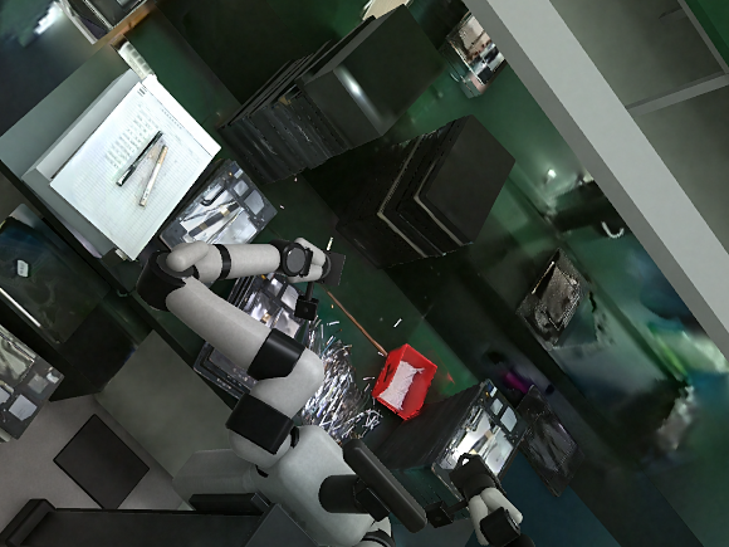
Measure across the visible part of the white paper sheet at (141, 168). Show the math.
True size: about 20.8 cm
Edges: (96, 129), (179, 201)
Size in pixels = sqrt((179 - 96)^2 + (201 - 129)^2) = 110 px
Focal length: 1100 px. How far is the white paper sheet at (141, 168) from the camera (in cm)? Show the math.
Depth = focal length * true size / size in pixels = 1100 * 20.8 / 110 = 208.0 cm
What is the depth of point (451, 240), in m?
2.336
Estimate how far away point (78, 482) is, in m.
2.588
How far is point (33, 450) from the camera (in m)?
2.545
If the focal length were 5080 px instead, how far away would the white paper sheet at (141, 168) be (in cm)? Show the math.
Depth = focal length * true size / size in pixels = 5080 * 20.8 / 110 = 960.6 cm
